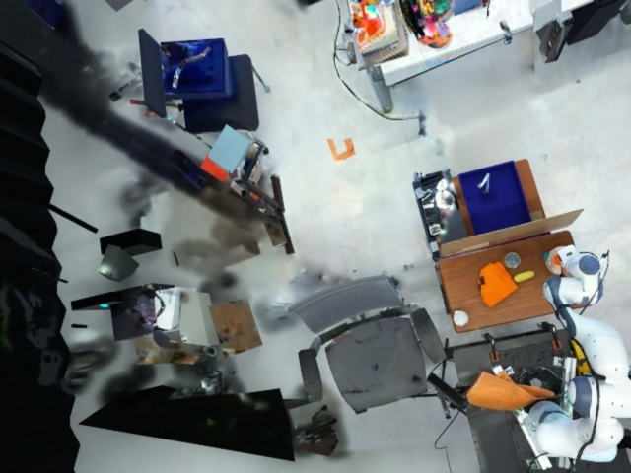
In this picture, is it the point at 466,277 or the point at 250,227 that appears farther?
the point at 250,227

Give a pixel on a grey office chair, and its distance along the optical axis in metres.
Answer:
(385,362), 2.387 metres

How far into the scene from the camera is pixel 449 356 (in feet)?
9.074

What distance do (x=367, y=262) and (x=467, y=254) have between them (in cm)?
92.8

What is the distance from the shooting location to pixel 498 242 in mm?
2157

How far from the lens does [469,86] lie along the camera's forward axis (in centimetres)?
303.3

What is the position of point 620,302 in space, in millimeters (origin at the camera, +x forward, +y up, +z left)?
(2669, -380, -1769)

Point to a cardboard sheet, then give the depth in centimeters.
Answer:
[452, 249], 210.9 centimeters

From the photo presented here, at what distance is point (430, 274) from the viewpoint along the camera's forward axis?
9.522 feet

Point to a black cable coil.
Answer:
(539, 372)

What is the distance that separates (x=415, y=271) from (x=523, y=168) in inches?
37.17

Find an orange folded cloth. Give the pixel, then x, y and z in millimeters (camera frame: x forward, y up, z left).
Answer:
[489,282], at (2094, -209, -792)

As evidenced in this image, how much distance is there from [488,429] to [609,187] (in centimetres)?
169.3

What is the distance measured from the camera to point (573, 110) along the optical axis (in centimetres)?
288.0

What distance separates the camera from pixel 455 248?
6.913 ft

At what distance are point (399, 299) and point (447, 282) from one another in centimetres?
23.3

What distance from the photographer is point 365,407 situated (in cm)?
237.3

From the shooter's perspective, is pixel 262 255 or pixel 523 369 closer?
pixel 523 369

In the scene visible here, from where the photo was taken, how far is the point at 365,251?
3005mm

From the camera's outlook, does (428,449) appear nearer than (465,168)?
Yes

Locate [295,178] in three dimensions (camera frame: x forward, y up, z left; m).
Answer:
(3.176, 0.398, 0.139)
